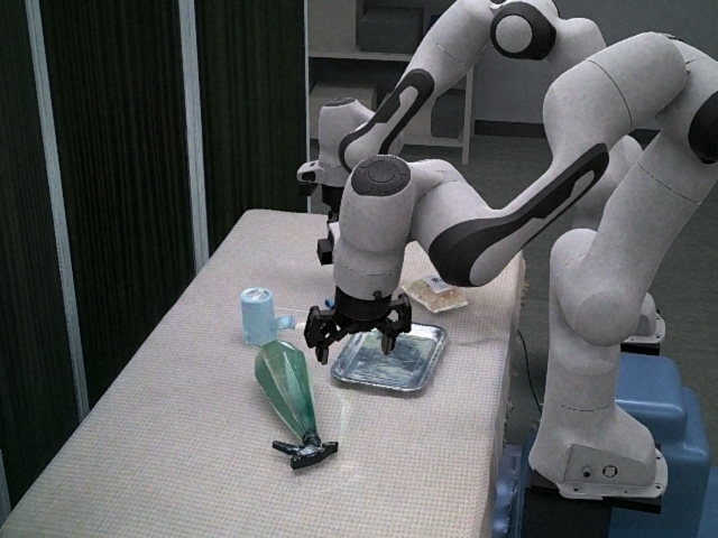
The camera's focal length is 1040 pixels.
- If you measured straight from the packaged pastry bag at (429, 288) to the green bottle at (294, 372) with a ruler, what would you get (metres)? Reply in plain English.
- Straight-line distance, the packaged pastry bag at (429, 288) to the green bottle at (294, 372): 0.48 m.
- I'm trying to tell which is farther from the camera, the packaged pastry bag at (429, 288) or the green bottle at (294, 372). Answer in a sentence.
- Of the packaged pastry bag at (429, 288) and the green bottle at (294, 372), the more remote from the camera is the packaged pastry bag.
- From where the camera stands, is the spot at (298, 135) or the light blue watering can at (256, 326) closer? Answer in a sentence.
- Out of the spot at (298, 135) and the light blue watering can at (256, 326), closest to the camera is the light blue watering can at (256, 326).
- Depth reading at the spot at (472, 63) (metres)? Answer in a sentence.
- From where the picture was taken, the spot at (472, 63) is about 2.01 m away.
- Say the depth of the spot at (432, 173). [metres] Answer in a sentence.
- The z-distance from the camera to the spot at (432, 173) is 1.27 m.
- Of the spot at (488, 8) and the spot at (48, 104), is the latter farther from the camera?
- yes
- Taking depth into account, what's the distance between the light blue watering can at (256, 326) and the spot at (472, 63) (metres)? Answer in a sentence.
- The 3D distance between the light blue watering can at (256, 326) and the spot at (472, 63) comes to 0.67 m.
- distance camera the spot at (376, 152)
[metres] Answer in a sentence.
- The distance between the lens and the spot at (376, 152) is 2.04 m.
